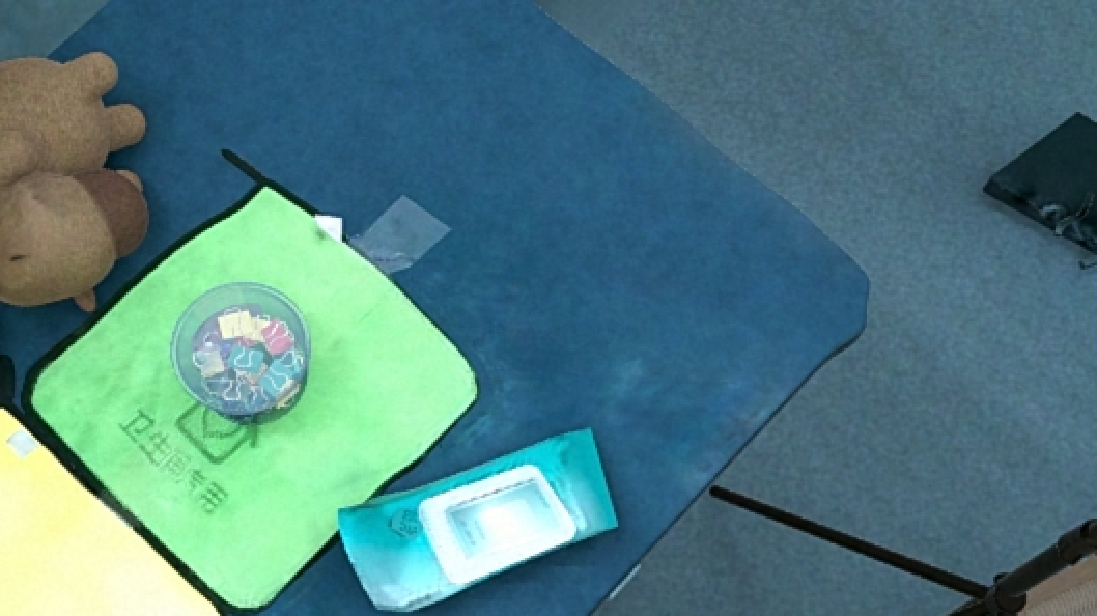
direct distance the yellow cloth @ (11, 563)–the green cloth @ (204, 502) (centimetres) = 16.1
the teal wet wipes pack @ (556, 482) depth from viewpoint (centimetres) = 108.1
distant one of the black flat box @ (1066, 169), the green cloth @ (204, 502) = black flat box
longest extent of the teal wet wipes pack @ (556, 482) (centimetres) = 21.3
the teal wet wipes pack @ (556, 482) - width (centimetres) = 8.9
